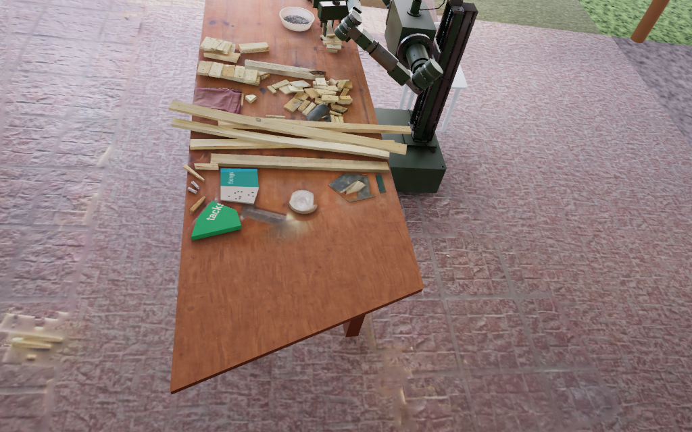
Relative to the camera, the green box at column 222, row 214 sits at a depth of 1.80m.
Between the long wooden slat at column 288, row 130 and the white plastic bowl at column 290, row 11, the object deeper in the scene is the white plastic bowl.
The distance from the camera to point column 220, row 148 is 2.03m.
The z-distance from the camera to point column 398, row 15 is 2.50m.
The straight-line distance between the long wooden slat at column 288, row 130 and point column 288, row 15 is 0.93m.
